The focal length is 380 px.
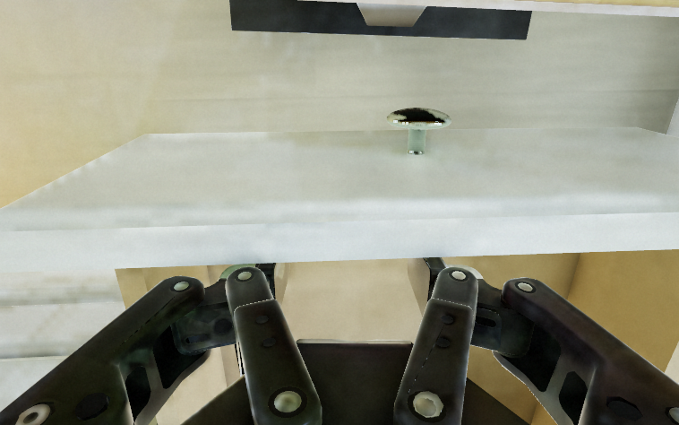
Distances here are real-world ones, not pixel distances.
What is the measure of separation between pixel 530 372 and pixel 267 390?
0.08m

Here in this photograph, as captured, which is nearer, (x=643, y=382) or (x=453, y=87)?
(x=643, y=382)

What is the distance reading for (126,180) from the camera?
0.499 feet

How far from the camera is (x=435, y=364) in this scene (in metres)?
0.08

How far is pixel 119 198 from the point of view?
134mm

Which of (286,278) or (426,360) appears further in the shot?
(286,278)

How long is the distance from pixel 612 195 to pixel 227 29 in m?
0.91

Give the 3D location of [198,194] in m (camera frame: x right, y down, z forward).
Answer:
(-0.051, -0.007, 0.138)

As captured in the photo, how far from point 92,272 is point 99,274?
12 mm

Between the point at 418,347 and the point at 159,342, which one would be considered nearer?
the point at 418,347

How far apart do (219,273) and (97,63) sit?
34.63 inches

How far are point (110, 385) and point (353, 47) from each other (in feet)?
3.06

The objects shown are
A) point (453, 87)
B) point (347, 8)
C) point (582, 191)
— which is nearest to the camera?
point (582, 191)

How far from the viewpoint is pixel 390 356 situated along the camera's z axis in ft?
0.29

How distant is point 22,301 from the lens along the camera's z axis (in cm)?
38.1

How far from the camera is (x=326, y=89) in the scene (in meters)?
0.94

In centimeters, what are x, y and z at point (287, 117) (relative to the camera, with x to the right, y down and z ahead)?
(-13.0, -23.8, 95.7)

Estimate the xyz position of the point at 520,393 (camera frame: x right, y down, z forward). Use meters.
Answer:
(0.152, 0.151, 0.318)

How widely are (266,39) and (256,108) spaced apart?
15.8 cm

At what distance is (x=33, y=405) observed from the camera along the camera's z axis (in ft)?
0.24

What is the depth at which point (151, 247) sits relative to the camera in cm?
12.5

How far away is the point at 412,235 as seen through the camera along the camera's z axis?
13.0 cm

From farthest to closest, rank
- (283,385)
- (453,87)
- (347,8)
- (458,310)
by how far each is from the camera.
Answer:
(453,87)
(347,8)
(458,310)
(283,385)
